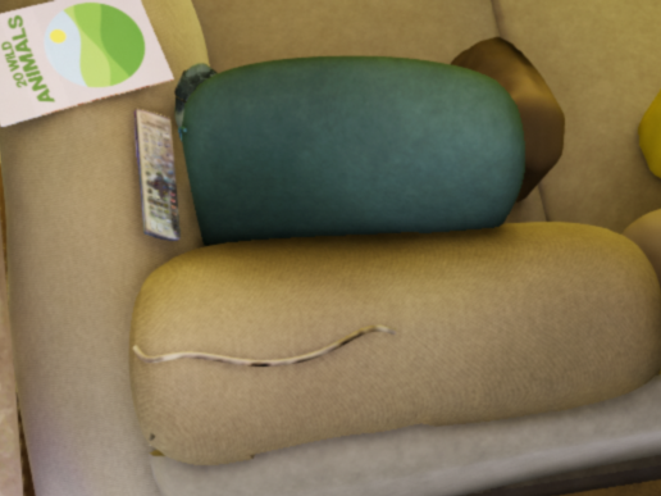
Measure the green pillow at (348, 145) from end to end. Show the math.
True size ~ 40.8 cm
Endpoints: (184, 155), (523, 135)
Size in the image = sqrt((523 - 184)**2 + (155 - 135)**2) = 340 px
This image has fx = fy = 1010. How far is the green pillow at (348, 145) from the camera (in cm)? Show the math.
Distance = focal length * true size / size in the image = 1010 * 40.8 / 340 = 121.2 cm
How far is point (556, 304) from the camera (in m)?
1.125
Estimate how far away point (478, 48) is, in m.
1.530
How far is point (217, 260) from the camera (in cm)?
118.3
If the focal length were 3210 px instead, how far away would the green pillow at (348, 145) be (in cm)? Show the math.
Distance = focal length * true size / size in the image = 3210 * 40.8 / 340 = 385.2 cm
